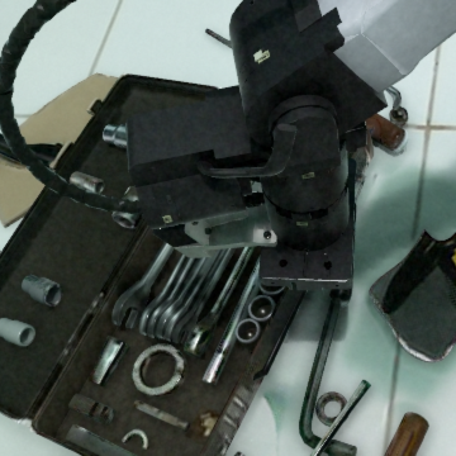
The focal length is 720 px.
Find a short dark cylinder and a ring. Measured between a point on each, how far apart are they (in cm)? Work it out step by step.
Short dark cylinder: at (79, 404), depth ≈ 67.7 cm
Ring: at (180, 379), depth ≈ 67.3 cm
Difference in the image plane ≈ 9.9 cm
Depth difference = 67.7 − 67.3 = 0.4 cm
Distance = √(difference in the image plane² + depth difference²) = √(9.9² + 0.4²) = 9.9 cm
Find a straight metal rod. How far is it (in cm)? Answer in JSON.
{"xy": [340, 421], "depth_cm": 61.8}
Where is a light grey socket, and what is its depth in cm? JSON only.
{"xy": [6, 328], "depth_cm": 70.0}
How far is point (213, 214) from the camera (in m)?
0.434
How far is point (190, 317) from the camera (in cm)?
68.9
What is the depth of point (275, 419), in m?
0.650
